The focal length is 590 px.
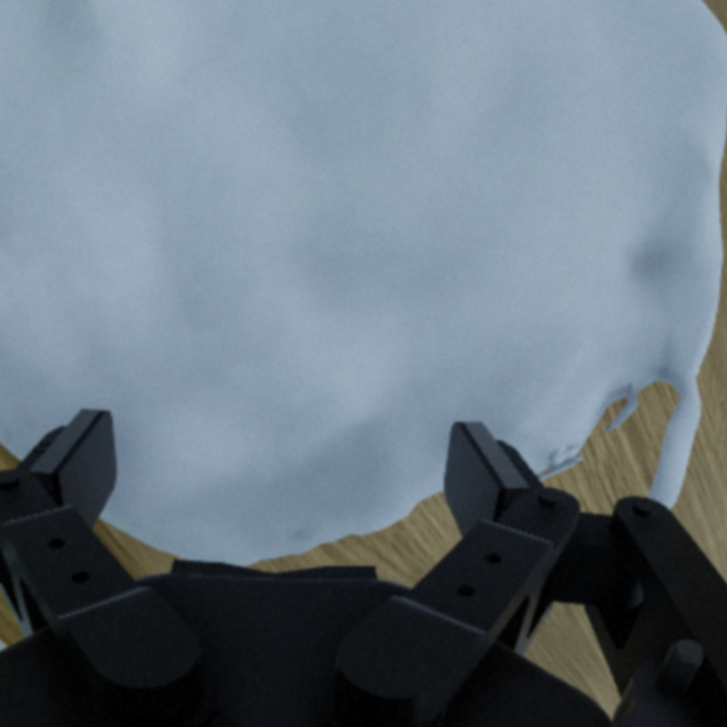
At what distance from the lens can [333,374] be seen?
0.183m

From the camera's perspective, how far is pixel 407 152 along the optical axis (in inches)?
6.78

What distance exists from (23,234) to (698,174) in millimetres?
219

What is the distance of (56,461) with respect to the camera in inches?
4.20

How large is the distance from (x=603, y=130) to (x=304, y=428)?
0.452ft

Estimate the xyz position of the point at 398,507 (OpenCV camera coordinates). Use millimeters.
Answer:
(12, 48, 193)

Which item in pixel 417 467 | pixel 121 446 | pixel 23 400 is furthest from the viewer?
pixel 417 467

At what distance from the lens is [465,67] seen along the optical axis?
163mm

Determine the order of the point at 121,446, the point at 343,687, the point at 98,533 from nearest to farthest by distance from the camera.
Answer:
1. the point at 343,687
2. the point at 121,446
3. the point at 98,533

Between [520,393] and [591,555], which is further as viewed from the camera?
[520,393]

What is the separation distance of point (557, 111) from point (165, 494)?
0.172 metres

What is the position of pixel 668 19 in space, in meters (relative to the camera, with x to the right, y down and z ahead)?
(0.105, -0.111, 0.157)

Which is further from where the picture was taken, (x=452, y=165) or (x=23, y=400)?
(x=452, y=165)

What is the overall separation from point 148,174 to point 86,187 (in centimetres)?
2.0

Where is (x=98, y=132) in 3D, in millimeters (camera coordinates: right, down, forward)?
(-80, -70, 159)

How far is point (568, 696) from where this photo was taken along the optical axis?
0.062m

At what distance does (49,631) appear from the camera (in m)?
0.064

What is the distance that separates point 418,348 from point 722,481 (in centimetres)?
20.2

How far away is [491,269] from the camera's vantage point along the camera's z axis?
0.181 m

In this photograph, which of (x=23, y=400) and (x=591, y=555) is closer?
(x=591, y=555)

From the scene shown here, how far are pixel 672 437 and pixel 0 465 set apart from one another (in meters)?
0.259

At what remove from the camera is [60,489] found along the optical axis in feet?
0.338

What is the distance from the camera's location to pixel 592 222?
7.06 inches
